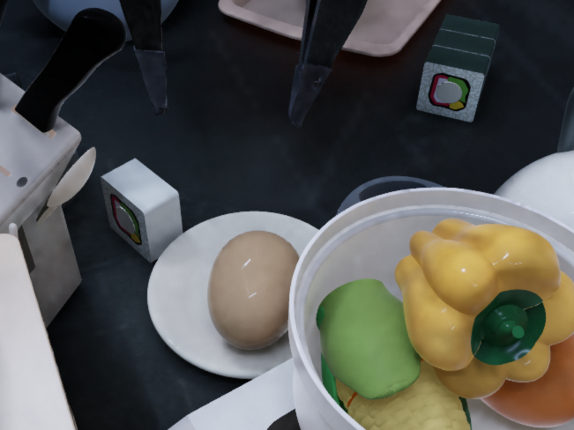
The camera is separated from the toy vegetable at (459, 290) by 7.6 inches.
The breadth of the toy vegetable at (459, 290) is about 2.1 inches.
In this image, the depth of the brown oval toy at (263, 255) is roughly 11.7 inches.
